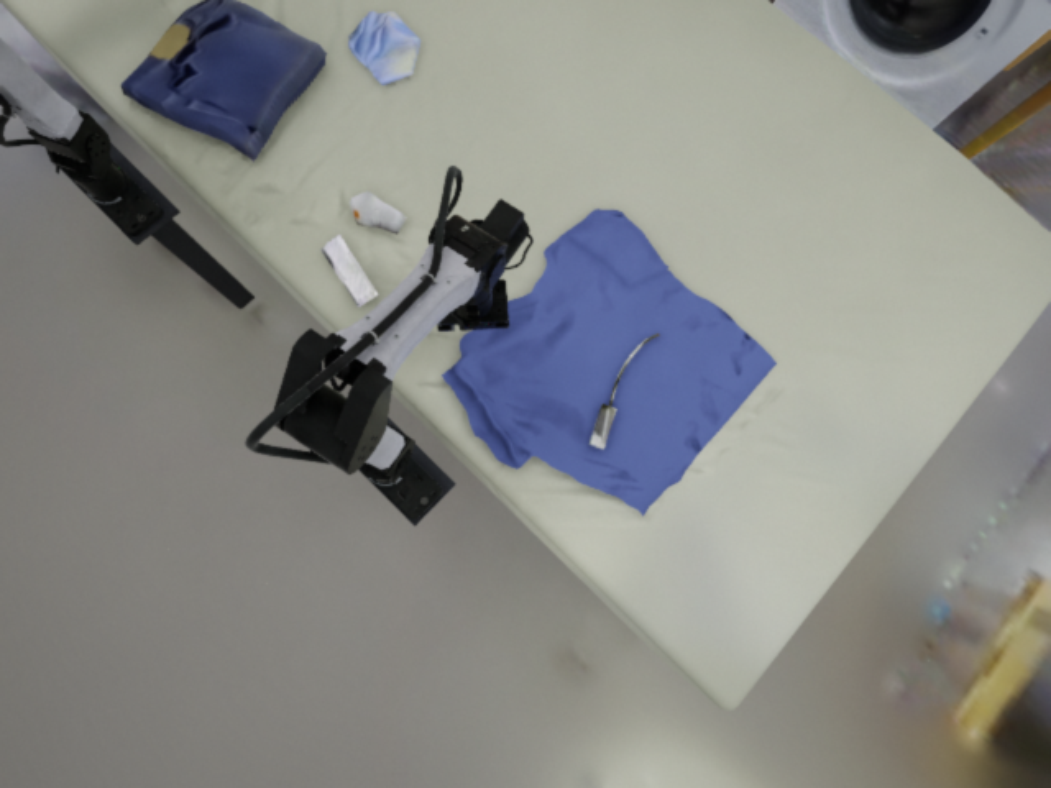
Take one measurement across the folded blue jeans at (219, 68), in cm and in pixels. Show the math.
True size ≈ 26.9 cm
Opposite edges: (161, 36), (288, 107)
Apparent size = sqrt((288 - 161)^2 + (107 - 36)^2) = 145 px
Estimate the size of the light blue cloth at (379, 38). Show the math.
True size ≈ 15.4 cm
Opposite edges: (361, 19), (412, 73)
Apparent size = sqrt((412 - 361)^2 + (73 - 19)^2) = 74 px
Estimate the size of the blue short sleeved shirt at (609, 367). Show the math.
True size ≈ 45.7 cm
Opposite edges: (515, 467), (685, 287)
Apparent size = sqrt((685 - 515)^2 + (467 - 287)^2) = 248 px
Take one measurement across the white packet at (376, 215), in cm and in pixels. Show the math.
True size ≈ 10.0 cm
Opposite edges: (350, 200), (399, 229)
Apparent size = sqrt((399 - 350)^2 + (229 - 200)^2) = 57 px
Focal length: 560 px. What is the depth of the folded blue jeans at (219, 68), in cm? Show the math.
Distance = focal length * true size / apparent size = 560 * 26.9 / 145 = 103.9 cm
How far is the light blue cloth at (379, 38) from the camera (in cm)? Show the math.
Distance = focal length * true size / apparent size = 560 * 15.4 / 74 = 116.5 cm
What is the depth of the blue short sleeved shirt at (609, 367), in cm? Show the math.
Distance = focal length * true size / apparent size = 560 * 45.7 / 248 = 103.2 cm
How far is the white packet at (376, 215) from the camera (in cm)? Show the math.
Distance = focal length * true size / apparent size = 560 * 10.0 / 57 = 98.2 cm
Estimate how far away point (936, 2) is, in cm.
136.8
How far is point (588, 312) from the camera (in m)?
0.994
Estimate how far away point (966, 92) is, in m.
1.459
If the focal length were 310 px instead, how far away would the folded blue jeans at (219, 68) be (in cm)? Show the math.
Distance = focal length * true size / apparent size = 310 * 26.9 / 145 = 57.5 cm
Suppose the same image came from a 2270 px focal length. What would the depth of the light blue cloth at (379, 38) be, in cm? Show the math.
Distance = focal length * true size / apparent size = 2270 * 15.4 / 74 = 472.4 cm
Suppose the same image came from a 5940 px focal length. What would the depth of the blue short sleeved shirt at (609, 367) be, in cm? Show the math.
Distance = focal length * true size / apparent size = 5940 * 45.7 / 248 = 1094.6 cm
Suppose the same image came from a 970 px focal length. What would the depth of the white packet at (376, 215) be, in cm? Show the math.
Distance = focal length * true size / apparent size = 970 * 10.0 / 57 = 170.2 cm
